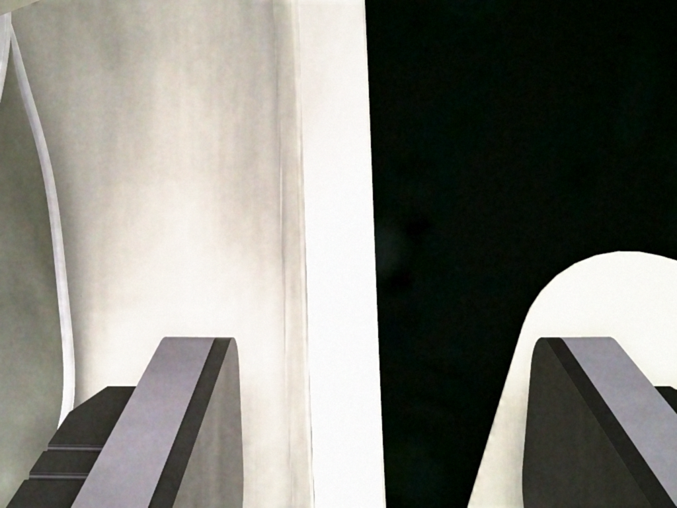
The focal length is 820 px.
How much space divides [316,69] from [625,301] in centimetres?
5.4

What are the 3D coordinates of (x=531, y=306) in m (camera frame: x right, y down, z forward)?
(0.026, 0.007, 0.109)

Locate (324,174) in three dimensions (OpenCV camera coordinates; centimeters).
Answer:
(-0.1, -0.8, 7.8)

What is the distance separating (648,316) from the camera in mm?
106

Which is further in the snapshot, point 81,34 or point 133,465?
point 81,34

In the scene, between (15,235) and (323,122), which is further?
(15,235)

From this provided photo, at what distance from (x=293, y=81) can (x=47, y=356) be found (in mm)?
51

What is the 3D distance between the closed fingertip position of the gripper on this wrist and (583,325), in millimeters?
41

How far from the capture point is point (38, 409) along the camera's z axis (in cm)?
10.9

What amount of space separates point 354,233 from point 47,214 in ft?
0.189

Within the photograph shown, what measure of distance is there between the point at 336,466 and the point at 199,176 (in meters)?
0.058

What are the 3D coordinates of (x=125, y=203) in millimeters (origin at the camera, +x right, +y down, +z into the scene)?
(-32, -8, 122)

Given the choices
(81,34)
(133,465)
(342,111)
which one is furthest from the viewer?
(81,34)

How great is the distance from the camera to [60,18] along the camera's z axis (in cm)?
12.7

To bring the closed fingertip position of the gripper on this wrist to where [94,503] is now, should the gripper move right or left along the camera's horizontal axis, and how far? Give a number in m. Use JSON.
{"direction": "left", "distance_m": 0.021}

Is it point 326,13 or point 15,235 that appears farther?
point 15,235

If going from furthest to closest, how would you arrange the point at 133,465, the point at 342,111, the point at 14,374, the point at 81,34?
the point at 81,34, the point at 14,374, the point at 342,111, the point at 133,465

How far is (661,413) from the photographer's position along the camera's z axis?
0.212 feet

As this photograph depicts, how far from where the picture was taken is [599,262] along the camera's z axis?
0.108m

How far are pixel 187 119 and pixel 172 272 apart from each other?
2.3cm

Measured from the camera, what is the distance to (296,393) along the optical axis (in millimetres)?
111

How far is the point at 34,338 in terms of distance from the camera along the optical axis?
10.9cm

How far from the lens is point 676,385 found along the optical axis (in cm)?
10.5

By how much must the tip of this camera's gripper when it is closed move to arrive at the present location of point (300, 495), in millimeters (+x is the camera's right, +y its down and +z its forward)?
(-10, 13, 31)

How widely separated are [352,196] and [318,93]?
0.011 meters

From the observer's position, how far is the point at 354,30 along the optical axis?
7.9 cm

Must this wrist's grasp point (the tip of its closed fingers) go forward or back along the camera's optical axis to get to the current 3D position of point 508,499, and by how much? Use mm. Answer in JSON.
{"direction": "forward", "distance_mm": 28}
